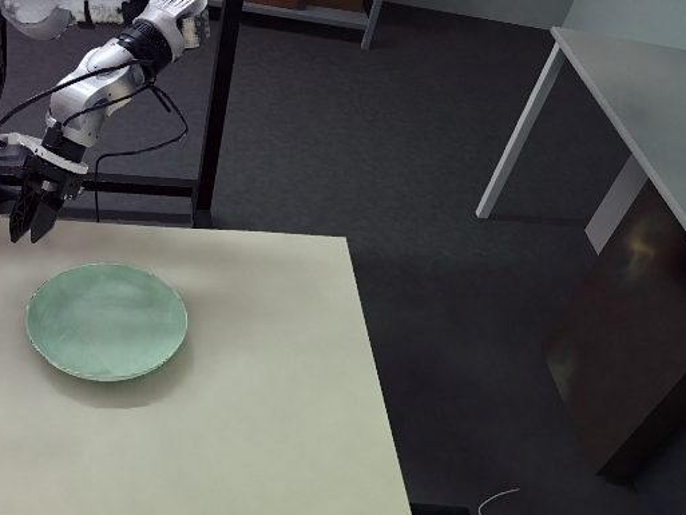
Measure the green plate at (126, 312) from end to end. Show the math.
Real span ≈ 19.1 cm
Edges: (25, 322), (187, 322)
Span in the image = 187 − 25 = 162 px
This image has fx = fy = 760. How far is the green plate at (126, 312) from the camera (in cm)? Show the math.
Depth = focal length × real span / span in the image = 760 × 19.1 / 162 = 89.6 cm
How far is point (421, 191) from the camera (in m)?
2.719
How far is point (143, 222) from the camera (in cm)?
226.8
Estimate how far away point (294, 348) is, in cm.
100.7
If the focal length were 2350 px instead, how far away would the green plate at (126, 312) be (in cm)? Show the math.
Depth = focal length × real span / span in the image = 2350 × 19.1 / 162 = 277.1 cm
